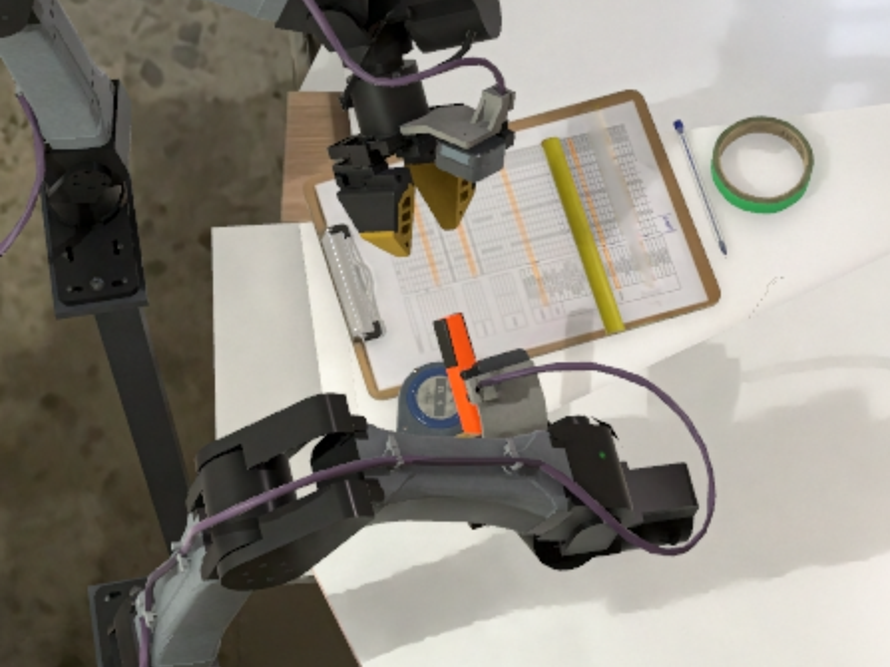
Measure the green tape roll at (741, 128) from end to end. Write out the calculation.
True size ≈ 8.8 cm
Opposite edges: (713, 152), (810, 176)
Apparent size = √((810 − 713)² + (176 − 152)²) = 100 px
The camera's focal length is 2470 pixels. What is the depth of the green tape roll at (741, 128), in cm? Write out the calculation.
Depth = focal length × true size ÷ apparent size = 2470 × 8.8 ÷ 100 = 217.4 cm
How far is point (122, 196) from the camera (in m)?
2.15
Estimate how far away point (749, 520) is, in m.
2.04
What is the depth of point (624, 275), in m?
2.16
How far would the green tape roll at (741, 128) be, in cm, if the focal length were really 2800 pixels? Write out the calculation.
Depth = focal length × true size ÷ apparent size = 2800 × 8.8 ÷ 100 = 246.4 cm
